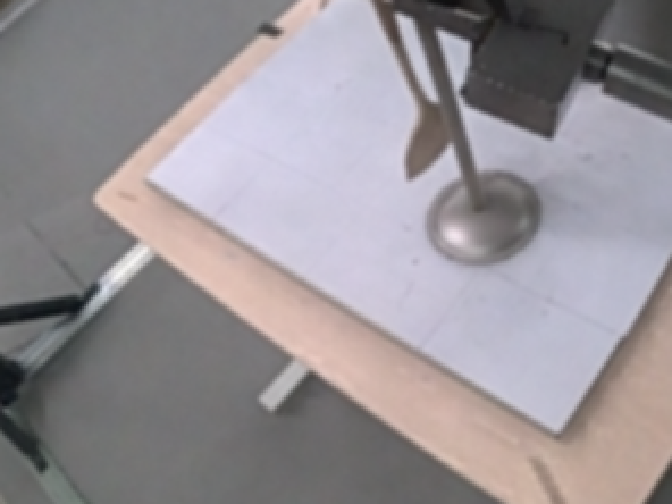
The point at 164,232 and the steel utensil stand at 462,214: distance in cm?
Around 48.3 cm.
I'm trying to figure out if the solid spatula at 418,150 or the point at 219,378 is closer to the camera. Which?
The solid spatula at 418,150.
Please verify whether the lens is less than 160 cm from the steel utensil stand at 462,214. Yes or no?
Yes.
